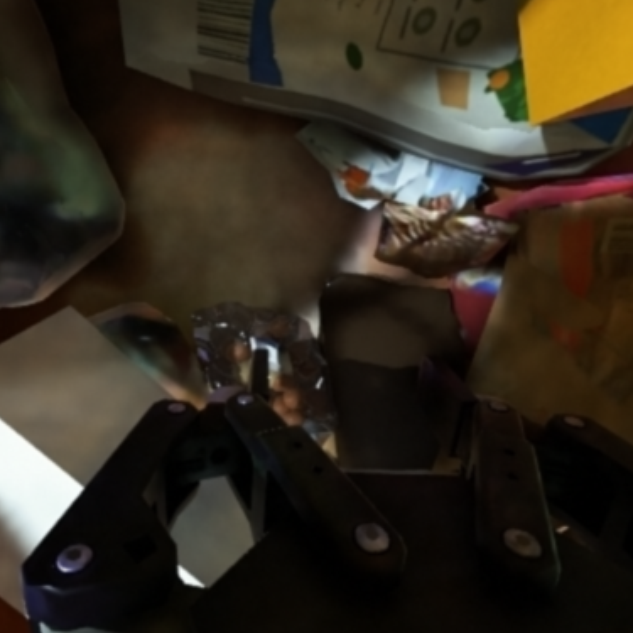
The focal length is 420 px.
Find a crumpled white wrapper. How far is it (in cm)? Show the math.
Pixel: (397, 179)
Edges: (377, 203), (396, 148)
Size in pixels = sqrt((396 - 377)^2 + (203 - 148)^2) = 58 px
True size: about 2.1 cm
Distance = focal length * true size / size in pixels = 420 * 2.1 / 58 = 15.2 cm
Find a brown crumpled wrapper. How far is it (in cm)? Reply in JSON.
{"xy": [449, 235], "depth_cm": 14.6}
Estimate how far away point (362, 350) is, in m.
0.176
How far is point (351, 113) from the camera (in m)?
0.133
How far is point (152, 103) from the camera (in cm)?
17.1
